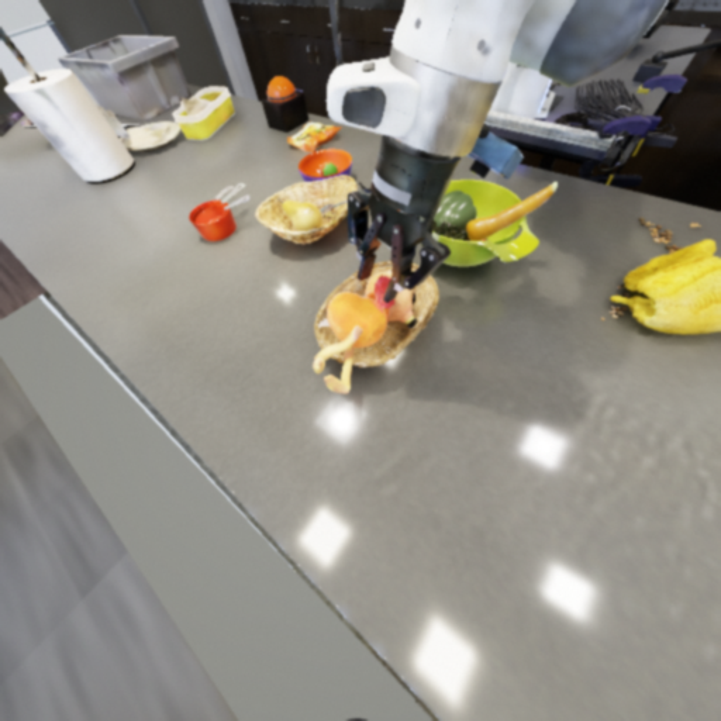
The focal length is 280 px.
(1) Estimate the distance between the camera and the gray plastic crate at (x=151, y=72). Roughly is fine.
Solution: approx. 1.03 meters
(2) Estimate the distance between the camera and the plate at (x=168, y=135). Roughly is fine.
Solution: approx. 0.98 meters
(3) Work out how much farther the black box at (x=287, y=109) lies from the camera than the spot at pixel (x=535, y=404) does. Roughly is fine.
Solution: approx. 0.48 meters
